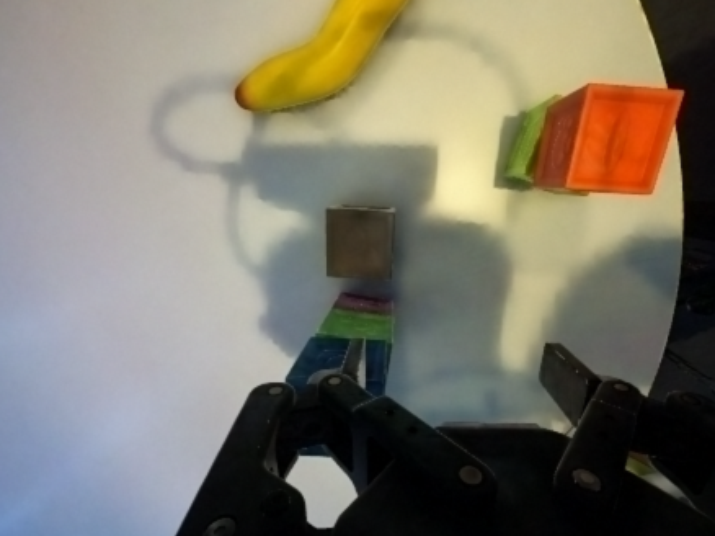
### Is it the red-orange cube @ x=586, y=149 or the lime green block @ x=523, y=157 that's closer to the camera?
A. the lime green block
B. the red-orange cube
B. the red-orange cube

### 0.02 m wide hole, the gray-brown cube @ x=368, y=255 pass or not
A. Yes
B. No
B. No

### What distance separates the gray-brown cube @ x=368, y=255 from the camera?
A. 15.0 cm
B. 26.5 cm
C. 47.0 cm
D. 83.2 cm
B. 26.5 cm

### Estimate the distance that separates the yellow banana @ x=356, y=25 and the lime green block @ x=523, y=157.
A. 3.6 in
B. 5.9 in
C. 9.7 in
B. 5.9 in

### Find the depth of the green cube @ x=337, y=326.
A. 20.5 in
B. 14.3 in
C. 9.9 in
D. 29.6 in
C. 9.9 in

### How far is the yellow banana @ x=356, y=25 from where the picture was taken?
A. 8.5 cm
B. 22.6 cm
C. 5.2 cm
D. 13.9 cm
B. 22.6 cm

